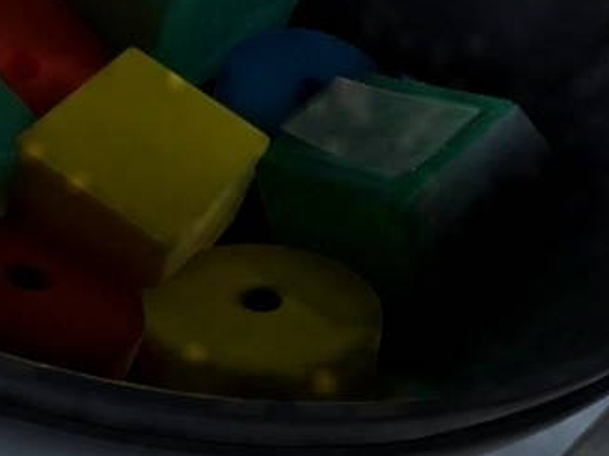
What's the distance between the spot at column 168, row 265 and the yellow block at column 179, row 162 in millimeters?
Answer:
roughly 15 mm
Next: the spot at column 583, row 147 or the yellow block at column 179, row 162, which is closer to the camera?
Answer:
Going with the yellow block at column 179, row 162.
How far is the spot at column 416, row 224 from where the picture was taken in millimeters?
Answer:
About 137 mm.
How far into the scene is the spot at column 306, row 268, counting from the camera in millimeters?
Answer:
I'd estimate 148 mm.
Please report the distance between the lens and the spot at column 103, row 384. I need it in millimeters.
Answer:
Somewhere near 74 mm.
Looking at this photo, what's the depth of the spot at column 168, row 265 in millimeters?
Answer:
I'd estimate 137 mm.
Please compute the straight-line distance between the spot at column 304, row 149 and the spot at column 103, row 384. I need it in millimeters.
Answer:
Roughly 82 mm.
Could you check if the spot at column 304, row 149 is closer to the camera than 90 mm? Return a boolean.
Answer:
False
